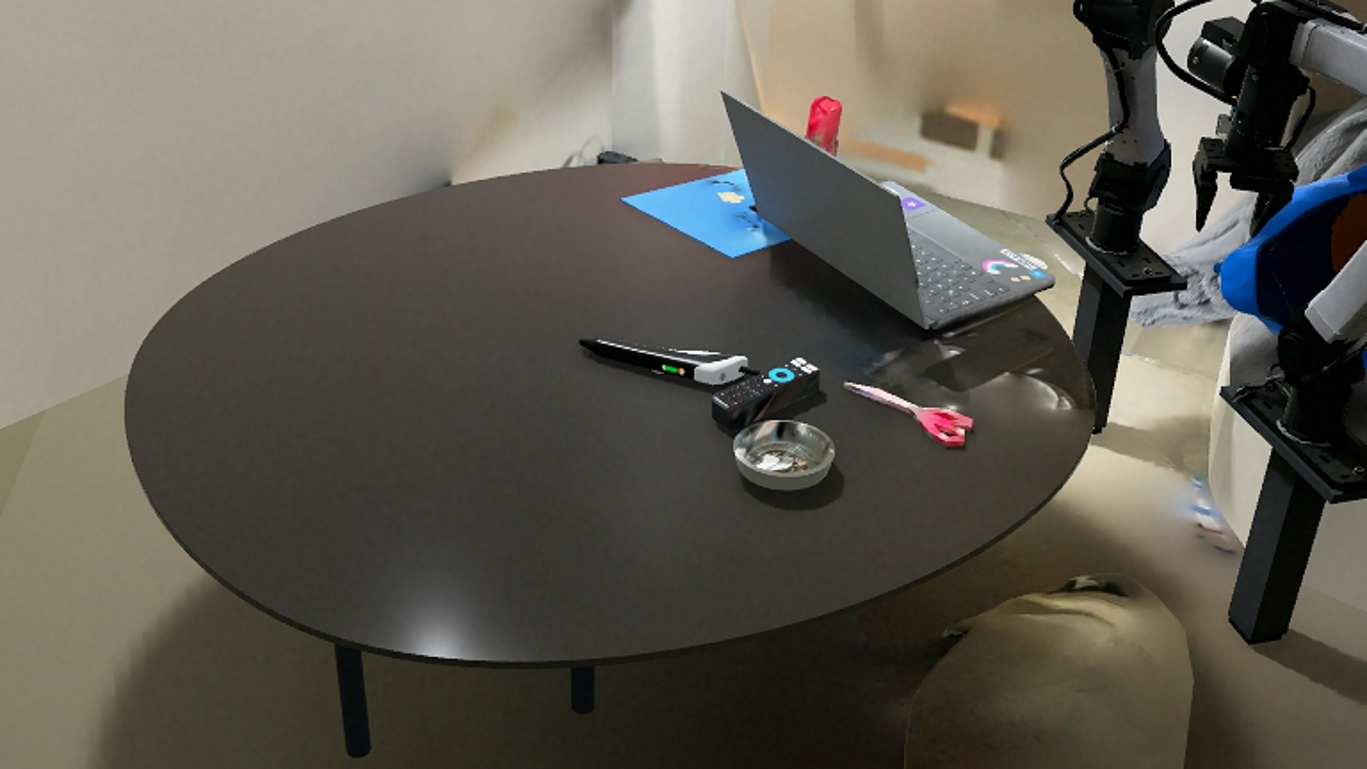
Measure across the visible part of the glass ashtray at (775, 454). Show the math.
Real span ≈ 10.1 cm
Endpoints: (735, 454), (834, 454)
Span in pixels = 834 - 735 = 99 px
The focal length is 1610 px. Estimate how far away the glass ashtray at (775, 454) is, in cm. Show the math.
Depth = focal length · real span / span in pixels = 1610 · 10.1 / 99 = 164.3 cm
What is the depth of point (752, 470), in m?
1.614
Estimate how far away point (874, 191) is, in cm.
177.6
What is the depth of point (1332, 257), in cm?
223.9
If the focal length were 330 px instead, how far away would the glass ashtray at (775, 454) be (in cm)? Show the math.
Depth = focal length · real span / span in pixels = 330 · 10.1 / 99 = 33.7 cm
